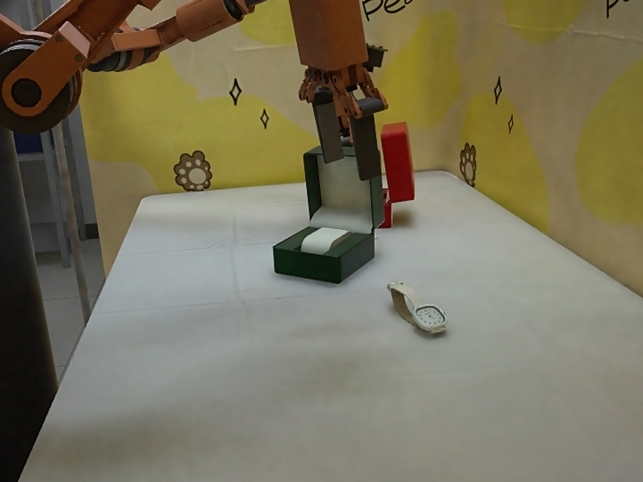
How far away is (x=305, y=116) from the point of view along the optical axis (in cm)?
138.5

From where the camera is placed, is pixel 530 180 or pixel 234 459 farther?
pixel 530 180

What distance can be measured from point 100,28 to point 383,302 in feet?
1.48

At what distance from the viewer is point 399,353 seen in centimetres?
73.1

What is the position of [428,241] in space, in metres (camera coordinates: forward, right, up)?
(1.054, 0.156, -0.001)

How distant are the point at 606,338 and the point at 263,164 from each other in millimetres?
816

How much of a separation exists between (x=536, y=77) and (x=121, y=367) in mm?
729

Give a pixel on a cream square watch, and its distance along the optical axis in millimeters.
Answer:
(435,322), 763 millimeters

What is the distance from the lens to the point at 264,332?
2.581 feet

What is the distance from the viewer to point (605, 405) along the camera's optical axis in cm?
62.9

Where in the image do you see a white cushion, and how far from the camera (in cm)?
(325, 235), 95.9 cm

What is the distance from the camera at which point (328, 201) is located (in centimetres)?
103.9

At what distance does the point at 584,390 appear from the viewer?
0.65 meters

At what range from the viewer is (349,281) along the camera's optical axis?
3.015ft

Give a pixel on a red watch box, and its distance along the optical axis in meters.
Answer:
[399, 139], 1.070 meters

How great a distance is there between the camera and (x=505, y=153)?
1.18 meters

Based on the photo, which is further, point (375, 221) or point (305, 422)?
point (375, 221)

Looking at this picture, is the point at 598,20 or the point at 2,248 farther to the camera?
the point at 598,20

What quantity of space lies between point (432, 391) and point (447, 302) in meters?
0.20

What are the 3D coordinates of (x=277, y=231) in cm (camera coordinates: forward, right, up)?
(113.5, -7.0, 1.6)
